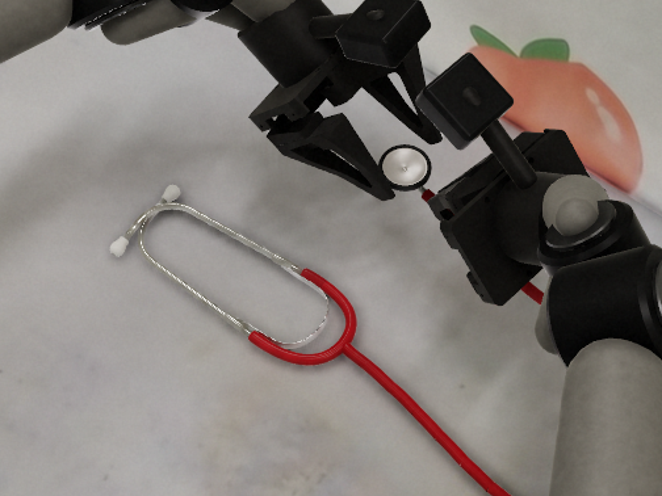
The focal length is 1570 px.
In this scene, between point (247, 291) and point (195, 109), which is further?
point (195, 109)

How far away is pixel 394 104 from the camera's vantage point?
3.489 feet

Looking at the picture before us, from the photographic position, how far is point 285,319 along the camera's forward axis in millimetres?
1115

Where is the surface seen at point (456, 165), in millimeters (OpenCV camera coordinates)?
(94, -62, 1177)

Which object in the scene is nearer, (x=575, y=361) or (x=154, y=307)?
(x=575, y=361)

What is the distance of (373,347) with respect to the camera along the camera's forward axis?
109.8 centimetres

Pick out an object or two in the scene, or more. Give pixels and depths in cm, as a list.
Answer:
- red stethoscope (174, 193): 116.9 cm

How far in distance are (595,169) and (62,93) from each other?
421 millimetres

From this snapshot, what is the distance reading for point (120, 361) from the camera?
1.105 m

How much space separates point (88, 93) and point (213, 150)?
11.8 cm

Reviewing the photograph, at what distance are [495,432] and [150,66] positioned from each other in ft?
1.369

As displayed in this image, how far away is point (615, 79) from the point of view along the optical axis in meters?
1.066

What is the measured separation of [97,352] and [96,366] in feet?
0.038

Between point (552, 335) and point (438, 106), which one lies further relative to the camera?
point (438, 106)

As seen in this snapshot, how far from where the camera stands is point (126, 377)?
1.098m

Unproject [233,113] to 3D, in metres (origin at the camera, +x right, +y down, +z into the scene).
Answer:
(-0.076, -0.105, 1.218)

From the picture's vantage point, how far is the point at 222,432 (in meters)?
1.070

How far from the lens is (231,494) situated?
104.5 cm
